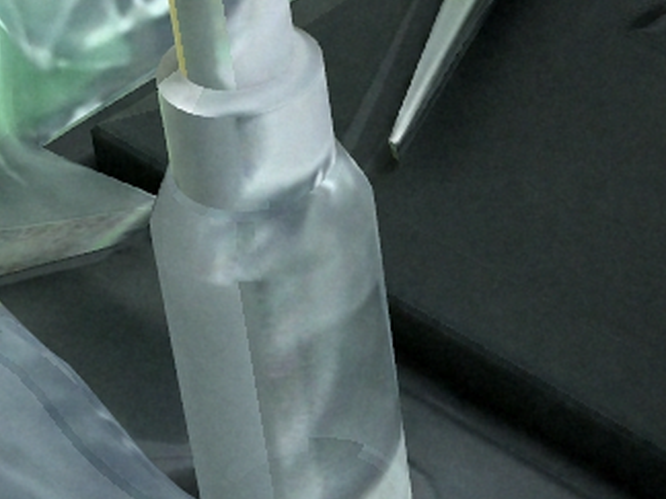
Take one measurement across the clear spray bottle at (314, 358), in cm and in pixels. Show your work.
True size ≈ 3.0 cm
Edge pixels: (178, 379), (392, 347)
Size in pixels = √((392 - 178)² + (379 - 347)²) = 216 px
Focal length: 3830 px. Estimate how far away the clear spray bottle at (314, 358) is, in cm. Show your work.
Distance = focal length · true size / size in pixels = 3830 · 3.0 / 216 = 53.2 cm
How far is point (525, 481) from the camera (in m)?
0.562
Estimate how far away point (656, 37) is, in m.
0.620
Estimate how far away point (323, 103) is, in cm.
51.5
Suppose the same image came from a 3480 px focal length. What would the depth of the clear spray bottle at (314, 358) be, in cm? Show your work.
Distance = focal length · true size / size in pixels = 3480 · 3.0 / 216 = 48.3 cm
